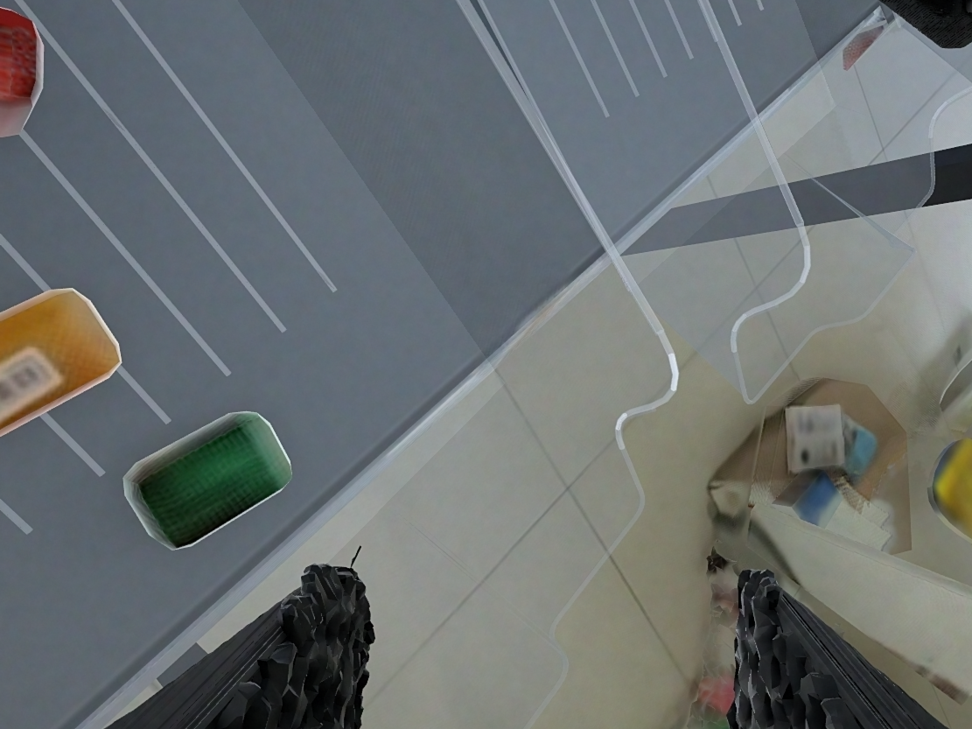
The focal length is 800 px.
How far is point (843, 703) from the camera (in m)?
0.064
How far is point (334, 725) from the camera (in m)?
0.085
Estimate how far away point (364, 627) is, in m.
0.096
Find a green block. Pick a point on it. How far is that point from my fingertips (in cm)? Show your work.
Where the fingertips would meet: pixel (548, 613), depth ≈ 9.6 cm
Green block: pixel (219, 454), depth ≈ 20.3 cm
Forward = object depth - fingertip depth = 20.3 - 9.6 = 10.7 cm
Right of the fingertips ≈ -8.5 cm
Down from the fingertips ≈ -0.7 cm
Straight-line distance = √(forward² + right² + down²) = √(10.7² + (-8.5)² + (-0.7)²) = 13.7 cm
